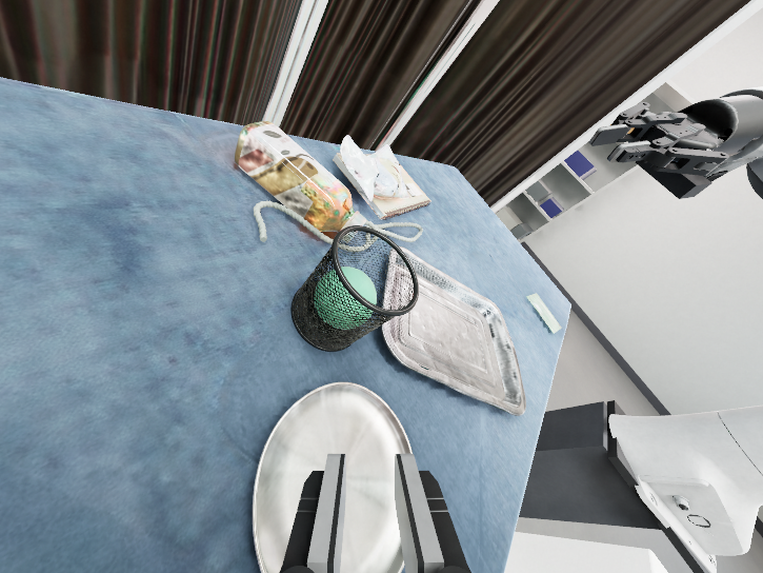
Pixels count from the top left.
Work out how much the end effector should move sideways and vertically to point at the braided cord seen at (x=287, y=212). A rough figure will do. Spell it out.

Left nine centimetres; up thirteen centimetres.

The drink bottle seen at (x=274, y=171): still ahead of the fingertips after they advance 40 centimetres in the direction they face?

No.

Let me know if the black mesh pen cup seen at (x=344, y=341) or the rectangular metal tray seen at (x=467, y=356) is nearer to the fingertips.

The black mesh pen cup.

